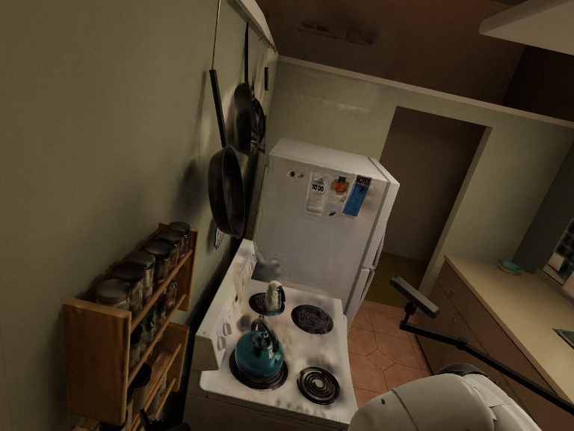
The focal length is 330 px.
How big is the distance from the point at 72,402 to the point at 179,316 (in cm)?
60.4

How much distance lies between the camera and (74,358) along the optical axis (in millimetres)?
507

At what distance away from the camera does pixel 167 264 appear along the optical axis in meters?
0.65

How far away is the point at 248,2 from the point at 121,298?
39.51 inches

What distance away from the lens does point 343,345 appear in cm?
155.2

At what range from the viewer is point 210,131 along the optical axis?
1.00 metres

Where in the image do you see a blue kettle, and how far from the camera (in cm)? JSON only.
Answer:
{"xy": [267, 366], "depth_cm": 123.3}

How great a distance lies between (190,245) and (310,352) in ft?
3.08

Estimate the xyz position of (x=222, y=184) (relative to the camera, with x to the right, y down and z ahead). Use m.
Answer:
(-0.161, -0.077, 0.813)

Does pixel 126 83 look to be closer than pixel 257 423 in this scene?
Yes

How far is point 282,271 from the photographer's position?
1.94 m

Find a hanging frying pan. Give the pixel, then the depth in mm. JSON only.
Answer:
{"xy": [229, 192], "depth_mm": 1057}

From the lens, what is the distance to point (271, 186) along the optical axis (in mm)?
1761

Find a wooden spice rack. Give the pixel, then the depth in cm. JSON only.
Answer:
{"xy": [95, 347], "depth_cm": 49.6}

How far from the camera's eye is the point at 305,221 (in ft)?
5.95

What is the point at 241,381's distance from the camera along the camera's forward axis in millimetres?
1248

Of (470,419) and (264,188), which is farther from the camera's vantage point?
(264,188)

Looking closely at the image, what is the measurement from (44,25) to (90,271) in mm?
346

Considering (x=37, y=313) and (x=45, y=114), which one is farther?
(x=37, y=313)

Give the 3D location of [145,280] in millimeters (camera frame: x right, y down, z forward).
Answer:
(-257, 119, 592)
